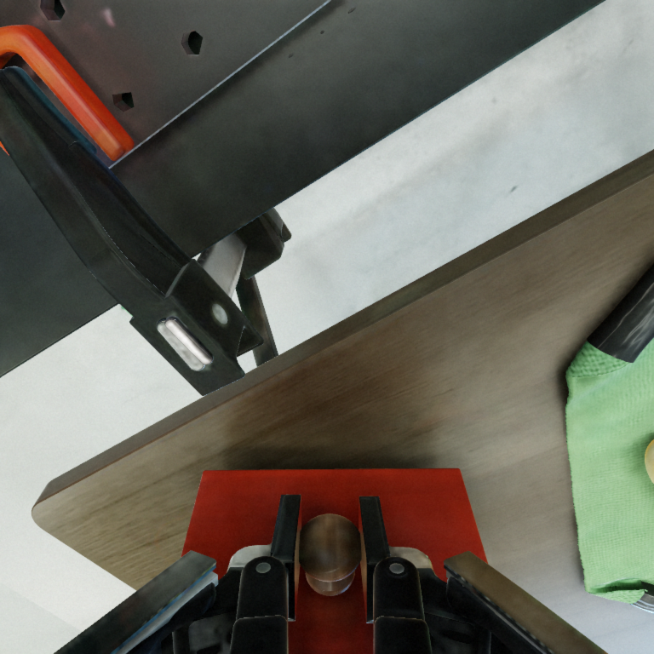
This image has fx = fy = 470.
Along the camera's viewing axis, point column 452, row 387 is 8 inches out.
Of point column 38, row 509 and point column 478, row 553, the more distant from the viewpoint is point column 38, row 509.
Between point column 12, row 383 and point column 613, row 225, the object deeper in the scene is point column 12, row 383.
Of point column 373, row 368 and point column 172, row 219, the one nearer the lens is point column 172, row 219.
